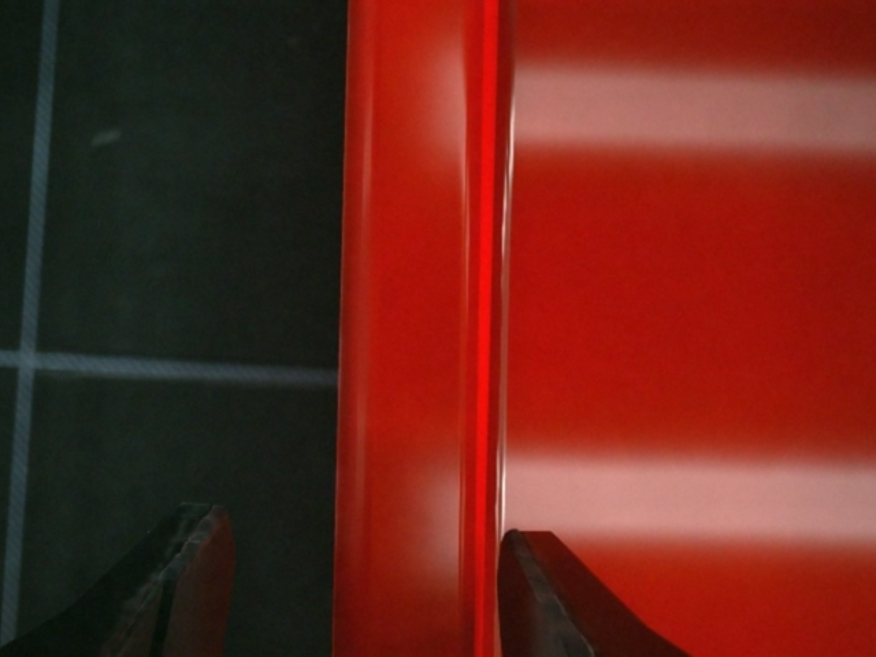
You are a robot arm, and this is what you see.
* **axial distance tip to pixel x=794, y=470:** 3.4 cm
* **pixel x=794, y=470 lateral offset from the gripper axis:** right 6.7 cm
* **gripper approach distance pixel x=294, y=197:** 7.2 cm
* **hand lateral shift for pixel x=36, y=371:** left 5.8 cm
* **pixel x=36, y=371 forward distance from tips along the tool axis:** 4.8 cm
